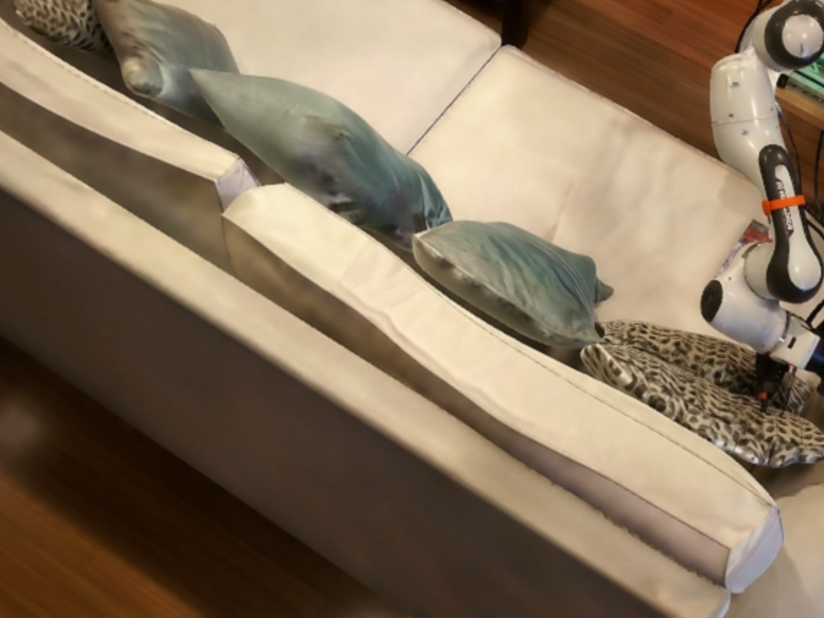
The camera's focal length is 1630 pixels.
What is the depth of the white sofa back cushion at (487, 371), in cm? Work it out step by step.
Real size ≈ 106.3 cm
Edges: (226, 209), (776, 552)
Size in pixels = √((776 - 226)² + (552 - 209)²) = 648 px
Distance from the camera = focal length × real size / size in pixels = 1630 × 106.3 / 648 = 267.4 cm
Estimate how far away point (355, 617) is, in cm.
329.0
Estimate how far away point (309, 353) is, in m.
2.728
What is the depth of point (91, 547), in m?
3.365
